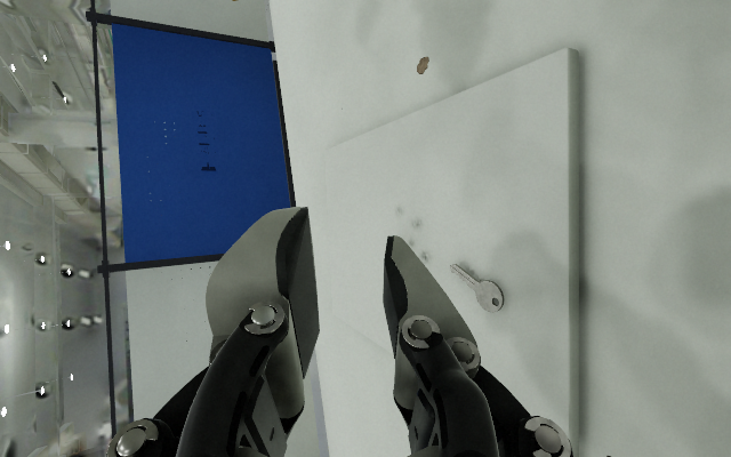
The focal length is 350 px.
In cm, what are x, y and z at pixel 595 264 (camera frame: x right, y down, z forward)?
(10.5, 1.6, 16.1)

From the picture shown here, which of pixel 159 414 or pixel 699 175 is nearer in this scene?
pixel 159 414

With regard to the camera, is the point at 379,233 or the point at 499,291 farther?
the point at 379,233

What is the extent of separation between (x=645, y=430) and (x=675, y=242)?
0.080 meters

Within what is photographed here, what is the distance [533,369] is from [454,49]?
198 mm

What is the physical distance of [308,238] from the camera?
10.4 centimetres

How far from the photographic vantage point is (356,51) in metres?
0.349

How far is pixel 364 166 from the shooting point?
33.3cm

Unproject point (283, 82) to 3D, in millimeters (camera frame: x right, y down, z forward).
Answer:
(-134, -239, 581)

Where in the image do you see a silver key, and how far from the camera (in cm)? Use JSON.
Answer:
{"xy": [488, 288], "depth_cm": 20.4}

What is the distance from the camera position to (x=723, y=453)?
12.6cm

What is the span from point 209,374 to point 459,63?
8.93 inches

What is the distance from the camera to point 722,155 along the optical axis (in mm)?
121

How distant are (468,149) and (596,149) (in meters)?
0.071

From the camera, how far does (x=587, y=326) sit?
0.166 meters

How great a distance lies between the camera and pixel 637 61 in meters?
0.141

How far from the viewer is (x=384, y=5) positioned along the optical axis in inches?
11.81

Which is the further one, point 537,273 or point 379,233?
point 379,233
